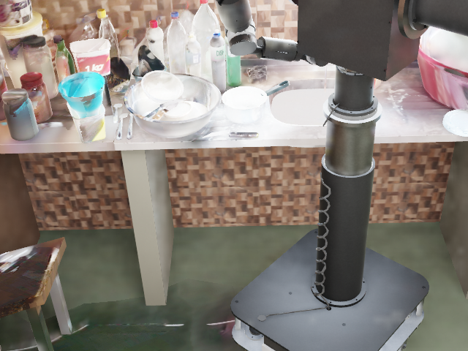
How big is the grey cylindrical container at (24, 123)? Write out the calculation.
Actual size ≈ 19.0 cm
Opposite edges: (13, 88), (26, 140)
Apparent size = √((26 - 13)² + (140 - 88)²) = 54 px
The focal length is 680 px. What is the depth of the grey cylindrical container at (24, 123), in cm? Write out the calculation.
Depth = focal length · actual size / apparent size = 680 · 19.0 / 54 = 239.3 cm
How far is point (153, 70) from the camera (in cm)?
264.1
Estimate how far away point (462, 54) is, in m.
2.385
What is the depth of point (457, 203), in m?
3.066
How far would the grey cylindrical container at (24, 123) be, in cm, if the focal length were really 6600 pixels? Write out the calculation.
Depth = focal length · actual size / apparent size = 6600 · 19.0 / 54 = 2322.2 cm
